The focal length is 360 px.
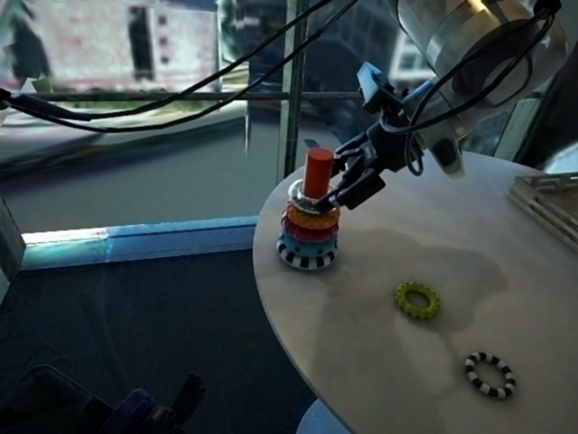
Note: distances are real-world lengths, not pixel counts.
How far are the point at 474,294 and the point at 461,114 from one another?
1.017ft

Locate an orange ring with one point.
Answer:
(330, 219)

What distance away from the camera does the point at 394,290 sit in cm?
58.4

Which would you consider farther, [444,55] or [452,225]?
[452,225]

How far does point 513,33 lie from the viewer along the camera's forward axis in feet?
0.862

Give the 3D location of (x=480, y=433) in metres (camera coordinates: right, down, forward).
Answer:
(0.220, 0.249, 0.416)

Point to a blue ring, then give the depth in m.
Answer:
(310, 251), 0.580 m

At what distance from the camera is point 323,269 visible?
0.610 m

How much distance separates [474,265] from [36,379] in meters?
0.702

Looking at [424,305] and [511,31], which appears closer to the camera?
[511,31]

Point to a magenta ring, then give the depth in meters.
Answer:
(299, 231), 0.566 meters

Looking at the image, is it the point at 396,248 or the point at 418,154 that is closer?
the point at 418,154

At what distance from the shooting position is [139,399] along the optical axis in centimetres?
41.5

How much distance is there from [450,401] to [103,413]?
430 millimetres

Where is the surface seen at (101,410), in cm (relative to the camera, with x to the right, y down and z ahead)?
(-23.5, 24.3, 45.2)

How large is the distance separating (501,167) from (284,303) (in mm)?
770

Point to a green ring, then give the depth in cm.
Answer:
(431, 297), 56.7 cm

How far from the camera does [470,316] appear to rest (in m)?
0.555

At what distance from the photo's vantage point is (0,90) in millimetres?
197

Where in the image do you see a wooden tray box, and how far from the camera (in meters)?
[551, 203], 0.745 meters

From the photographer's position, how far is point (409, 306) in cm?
54.6

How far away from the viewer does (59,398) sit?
46.1 centimetres
